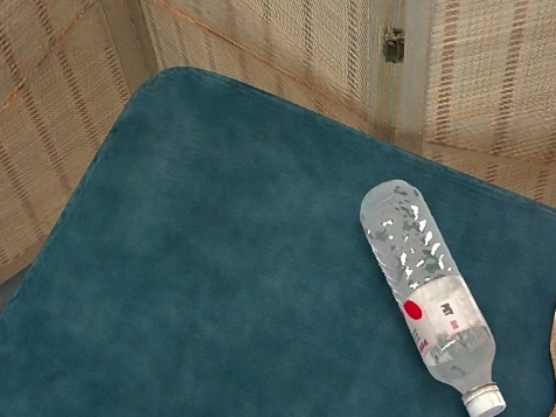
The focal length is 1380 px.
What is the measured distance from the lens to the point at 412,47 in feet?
4.014

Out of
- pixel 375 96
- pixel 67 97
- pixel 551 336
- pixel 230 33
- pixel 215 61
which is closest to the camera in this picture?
pixel 551 336

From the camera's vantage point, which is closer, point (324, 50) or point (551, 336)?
point (551, 336)

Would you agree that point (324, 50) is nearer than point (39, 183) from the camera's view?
Yes

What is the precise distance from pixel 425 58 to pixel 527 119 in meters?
0.196

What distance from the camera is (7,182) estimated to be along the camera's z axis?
188.1 centimetres

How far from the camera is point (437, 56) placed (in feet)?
4.113

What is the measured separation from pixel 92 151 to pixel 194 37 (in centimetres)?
36.3

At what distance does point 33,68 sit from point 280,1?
49.5 centimetres

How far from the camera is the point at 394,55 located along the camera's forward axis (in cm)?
121.5

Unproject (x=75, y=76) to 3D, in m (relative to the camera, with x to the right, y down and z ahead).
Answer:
(-0.268, -0.174, 1.825)

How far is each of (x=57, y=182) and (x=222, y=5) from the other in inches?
21.46

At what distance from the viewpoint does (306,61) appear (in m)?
1.416

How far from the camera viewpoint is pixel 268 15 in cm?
142.5

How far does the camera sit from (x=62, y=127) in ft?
6.171

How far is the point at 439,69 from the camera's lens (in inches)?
50.12

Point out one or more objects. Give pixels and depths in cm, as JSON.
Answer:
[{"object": "clear plastic water bottle", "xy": [409, 254], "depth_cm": 119.2}]

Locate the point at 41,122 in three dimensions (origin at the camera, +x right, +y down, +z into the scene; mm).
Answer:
(-315, -115, 1841)
